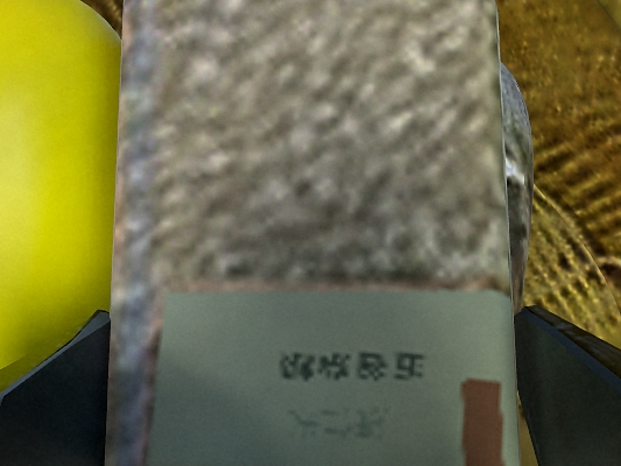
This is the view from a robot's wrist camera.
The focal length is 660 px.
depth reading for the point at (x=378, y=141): 14.2 centimeters
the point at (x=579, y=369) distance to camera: 10.7 centimeters
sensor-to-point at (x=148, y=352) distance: 13.4 centimeters
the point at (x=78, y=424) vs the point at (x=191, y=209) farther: The point at (x=191, y=209)
